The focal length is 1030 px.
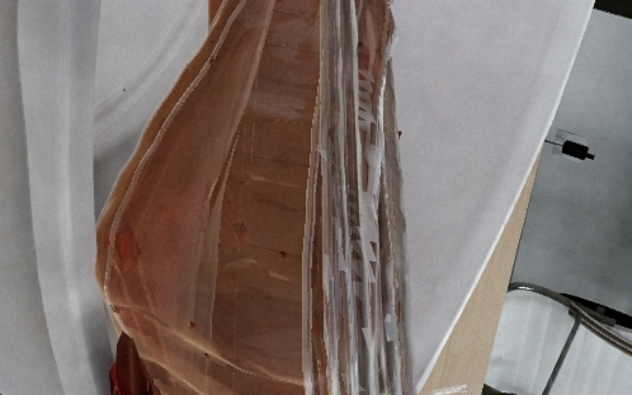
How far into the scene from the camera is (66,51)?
0.301ft

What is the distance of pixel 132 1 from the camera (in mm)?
253

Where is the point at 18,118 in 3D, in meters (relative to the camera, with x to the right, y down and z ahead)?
(-0.030, -0.008, 0.106)

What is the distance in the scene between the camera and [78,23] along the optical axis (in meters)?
0.09

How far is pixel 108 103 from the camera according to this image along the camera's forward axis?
26.0 cm

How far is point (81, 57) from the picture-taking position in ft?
0.31

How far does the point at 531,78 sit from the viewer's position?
0.969 feet

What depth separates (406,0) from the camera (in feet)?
1.00

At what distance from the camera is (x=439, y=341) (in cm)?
27.1

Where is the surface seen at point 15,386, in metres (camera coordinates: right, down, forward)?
(-0.043, 0.027, 0.150)

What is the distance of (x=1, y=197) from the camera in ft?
0.37

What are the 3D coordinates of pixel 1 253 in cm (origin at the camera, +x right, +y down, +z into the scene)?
(-3.5, 0.6, 11.8)
